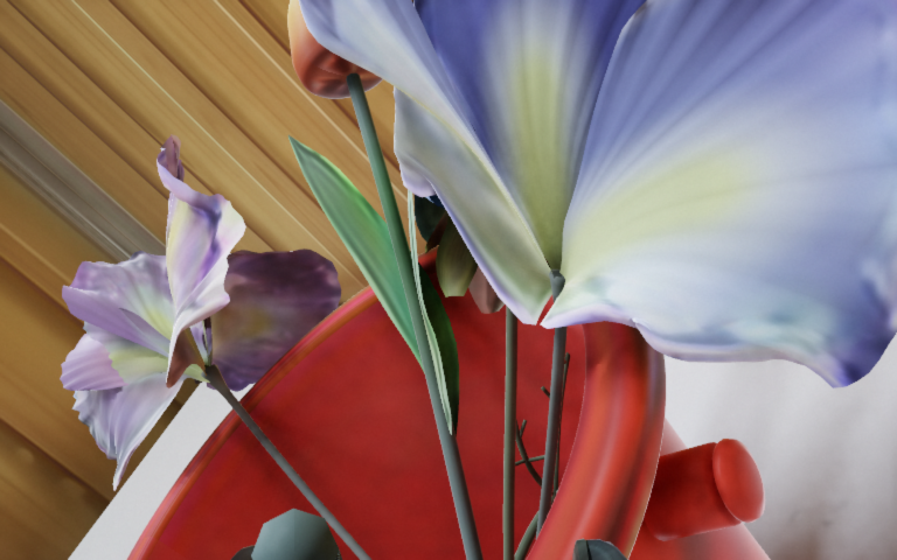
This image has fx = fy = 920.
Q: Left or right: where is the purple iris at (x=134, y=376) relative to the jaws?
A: left
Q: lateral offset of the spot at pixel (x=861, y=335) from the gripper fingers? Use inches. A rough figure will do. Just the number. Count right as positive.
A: +3
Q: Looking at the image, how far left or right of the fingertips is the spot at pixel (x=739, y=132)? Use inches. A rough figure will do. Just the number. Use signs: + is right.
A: +2
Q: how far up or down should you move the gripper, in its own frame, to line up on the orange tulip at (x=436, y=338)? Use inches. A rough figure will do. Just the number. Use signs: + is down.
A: +3
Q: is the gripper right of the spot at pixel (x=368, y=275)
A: Yes.
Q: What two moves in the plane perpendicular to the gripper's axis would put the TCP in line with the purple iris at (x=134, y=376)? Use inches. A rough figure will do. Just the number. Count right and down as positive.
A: -4, +4
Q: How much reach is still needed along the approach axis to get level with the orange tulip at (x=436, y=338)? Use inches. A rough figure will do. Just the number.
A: 7
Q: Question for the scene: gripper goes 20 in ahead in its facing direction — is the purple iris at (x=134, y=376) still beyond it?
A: No.
